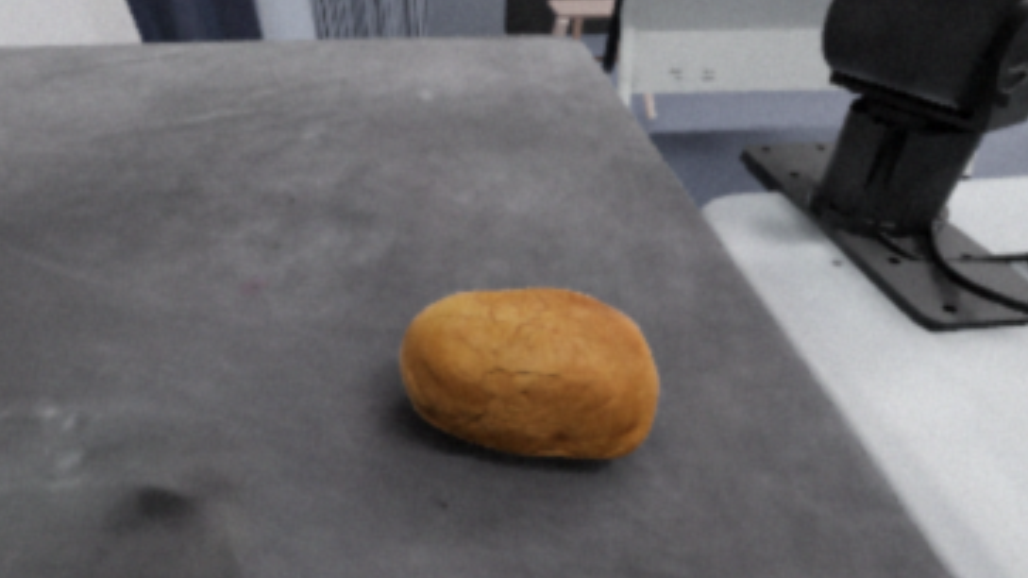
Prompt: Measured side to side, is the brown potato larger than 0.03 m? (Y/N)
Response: Y

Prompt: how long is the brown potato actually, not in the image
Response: Maybe 0.088 m.

